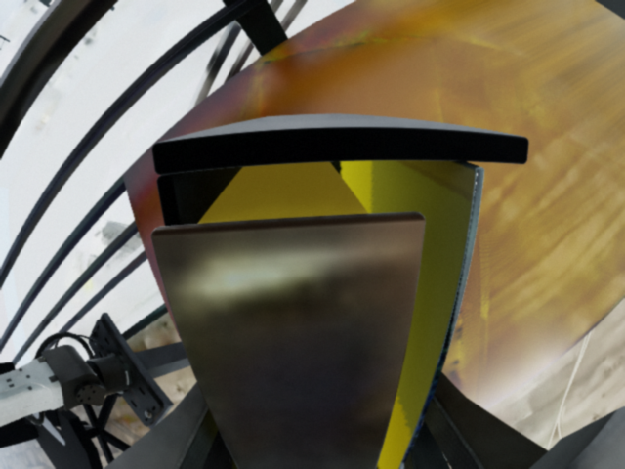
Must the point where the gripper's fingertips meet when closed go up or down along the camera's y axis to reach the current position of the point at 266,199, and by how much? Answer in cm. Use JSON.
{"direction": "up", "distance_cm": 4.9}

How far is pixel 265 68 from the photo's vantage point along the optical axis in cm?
42.9

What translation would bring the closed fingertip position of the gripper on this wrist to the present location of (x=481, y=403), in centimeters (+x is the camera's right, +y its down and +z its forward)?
(19.8, 15.7, 19.1)

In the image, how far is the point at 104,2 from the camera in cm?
25.5

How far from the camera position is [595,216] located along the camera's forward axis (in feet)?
0.900

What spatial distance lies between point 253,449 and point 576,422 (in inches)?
56.79

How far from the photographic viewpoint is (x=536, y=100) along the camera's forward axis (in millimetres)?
311

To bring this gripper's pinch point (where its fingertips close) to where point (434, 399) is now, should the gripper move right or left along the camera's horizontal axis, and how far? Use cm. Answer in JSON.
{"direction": "right", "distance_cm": 2.8}

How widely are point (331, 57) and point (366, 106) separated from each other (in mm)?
105

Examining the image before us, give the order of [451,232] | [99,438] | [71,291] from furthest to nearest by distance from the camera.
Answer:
[99,438] > [71,291] > [451,232]

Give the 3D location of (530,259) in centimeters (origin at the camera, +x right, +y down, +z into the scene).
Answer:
(25.3, 2.9, 29.7)

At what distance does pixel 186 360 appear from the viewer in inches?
22.18

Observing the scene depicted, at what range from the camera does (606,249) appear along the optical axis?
0.264 m

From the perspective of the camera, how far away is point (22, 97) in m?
0.279

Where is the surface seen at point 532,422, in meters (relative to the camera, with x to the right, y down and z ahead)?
(0.834, 0.712, 0.809)

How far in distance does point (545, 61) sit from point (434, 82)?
19.1cm

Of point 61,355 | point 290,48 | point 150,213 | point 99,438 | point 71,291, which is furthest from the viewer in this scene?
point 99,438

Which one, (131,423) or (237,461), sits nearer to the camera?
(237,461)

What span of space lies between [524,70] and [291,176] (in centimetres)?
43.5

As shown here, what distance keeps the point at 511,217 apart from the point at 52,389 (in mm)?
606

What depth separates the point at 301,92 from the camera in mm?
405

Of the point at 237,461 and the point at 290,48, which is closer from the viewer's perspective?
the point at 237,461

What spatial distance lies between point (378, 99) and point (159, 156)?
38.4 centimetres

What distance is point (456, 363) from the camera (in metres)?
0.306

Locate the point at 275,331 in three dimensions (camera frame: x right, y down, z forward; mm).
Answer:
(-6, 15, 46)

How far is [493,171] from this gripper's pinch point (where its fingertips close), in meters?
0.331

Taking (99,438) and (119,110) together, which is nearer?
(119,110)
